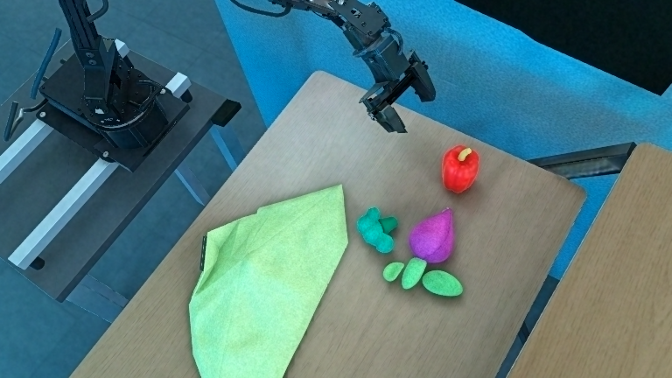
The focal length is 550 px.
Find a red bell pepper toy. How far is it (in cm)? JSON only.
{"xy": [466, 165], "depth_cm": 69.0}
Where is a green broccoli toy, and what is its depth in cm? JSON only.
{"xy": [367, 227], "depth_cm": 68.9}
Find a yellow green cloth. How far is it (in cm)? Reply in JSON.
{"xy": [272, 297], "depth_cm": 66.6}
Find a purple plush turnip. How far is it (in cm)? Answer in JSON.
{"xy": [424, 247], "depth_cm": 66.1}
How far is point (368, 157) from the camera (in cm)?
77.5
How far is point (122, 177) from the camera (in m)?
0.857
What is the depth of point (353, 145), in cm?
78.7
